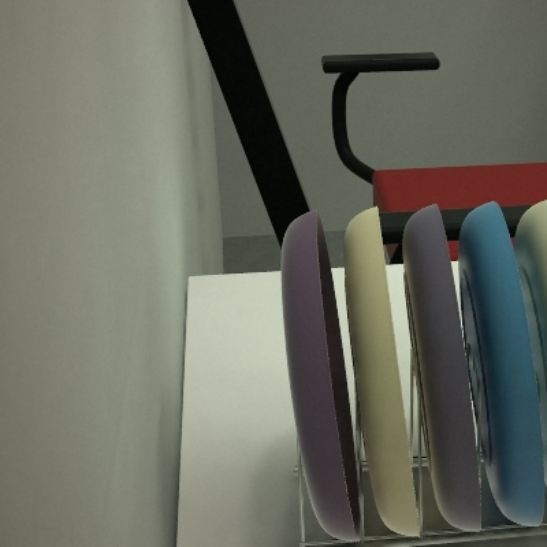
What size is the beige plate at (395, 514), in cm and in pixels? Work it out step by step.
Real size ~ 17.9 cm
Opposite edges: (356, 216), (397, 533)
Size in pixels = sqrt((397 - 356)**2 + (533 - 216)**2) = 320 px
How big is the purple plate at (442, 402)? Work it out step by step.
Real size ~ 18.2 cm
Opposite edges: (419, 210), (462, 529)
Size in pixels = sqrt((462 - 419)**2 + (529 - 210)**2) = 322 px
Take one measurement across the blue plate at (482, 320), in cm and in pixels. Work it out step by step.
Real size ~ 18.4 cm
Opposite edges: (476, 208), (525, 525)
Size in pixels = sqrt((525 - 476)**2 + (525 - 208)**2) = 321 px
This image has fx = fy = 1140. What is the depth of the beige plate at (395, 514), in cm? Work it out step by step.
Depth = focal length * real size / size in pixels = 1140 * 17.9 / 320 = 63.8 cm
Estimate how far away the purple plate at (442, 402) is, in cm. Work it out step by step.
Depth = focal length * real size / size in pixels = 1140 * 18.2 / 322 = 64.4 cm
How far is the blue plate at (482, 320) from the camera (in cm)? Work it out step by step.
Depth = focal length * real size / size in pixels = 1140 * 18.4 / 321 = 65.3 cm
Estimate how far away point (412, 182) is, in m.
2.214
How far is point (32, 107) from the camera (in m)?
0.311
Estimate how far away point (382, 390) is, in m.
0.588
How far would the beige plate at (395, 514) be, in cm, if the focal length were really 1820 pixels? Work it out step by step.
Depth = focal length * real size / size in pixels = 1820 * 17.9 / 320 = 101.8 cm
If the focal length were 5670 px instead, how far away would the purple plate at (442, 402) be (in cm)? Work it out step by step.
Depth = focal length * real size / size in pixels = 5670 * 18.2 / 322 = 320.5 cm
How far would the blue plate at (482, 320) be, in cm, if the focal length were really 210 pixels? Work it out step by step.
Depth = focal length * real size / size in pixels = 210 * 18.4 / 321 = 12.0 cm
